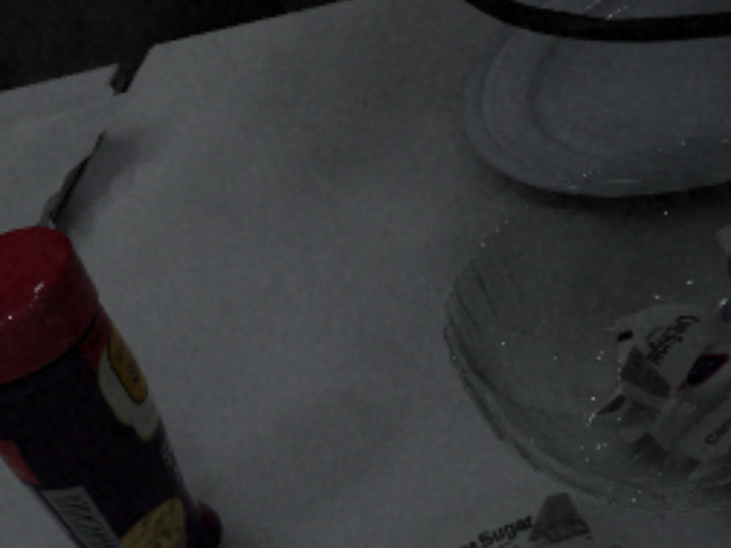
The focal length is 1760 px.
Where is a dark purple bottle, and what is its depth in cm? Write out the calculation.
Position in the image: (123, 459)
Endpoints: (41, 507), (167, 433)
Span in pixels = √((167 - 41)² + (507 - 433)²) = 146 px
True span ≈ 4.4 cm
Depth = focal length · true span / span in pixels = 1760 · 4.4 / 146 = 53.0 cm
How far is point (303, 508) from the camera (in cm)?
56.4
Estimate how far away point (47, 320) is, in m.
0.489
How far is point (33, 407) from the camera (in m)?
0.502
